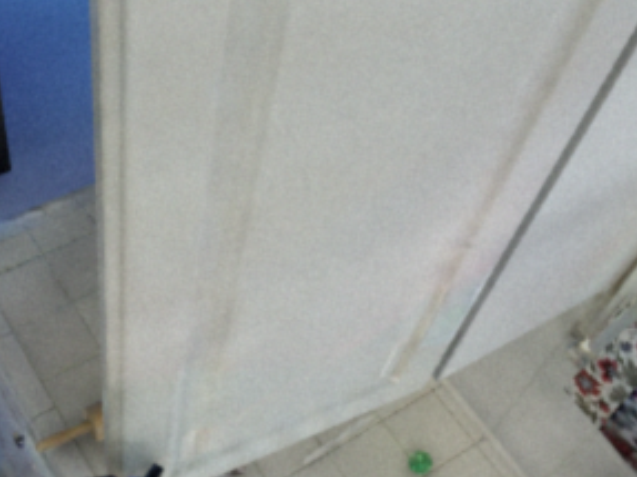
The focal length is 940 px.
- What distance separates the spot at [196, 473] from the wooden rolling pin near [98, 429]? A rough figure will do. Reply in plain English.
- The Euclidean distance from the spot at [196, 473] to the wooden rolling pin near [98, 429] measures 55 cm.
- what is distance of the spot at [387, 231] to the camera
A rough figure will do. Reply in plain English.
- The z-distance from the camera to the spot at [387, 231] is 69 cm.
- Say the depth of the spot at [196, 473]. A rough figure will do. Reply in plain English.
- Along the camera's viewing axis, the spot at [196, 473] is 91 cm out.
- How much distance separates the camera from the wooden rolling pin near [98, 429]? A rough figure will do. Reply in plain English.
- From the lens, the wooden rolling pin near [98, 429] is about 141 cm away.
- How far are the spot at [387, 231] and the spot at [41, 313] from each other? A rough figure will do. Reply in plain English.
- The distance separating the spot at [387, 231] and the spot at [41, 313] is roughly 102 cm.
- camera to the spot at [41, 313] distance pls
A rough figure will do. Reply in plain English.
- The z-distance from the camera to the spot at [41, 313] is 156 cm.
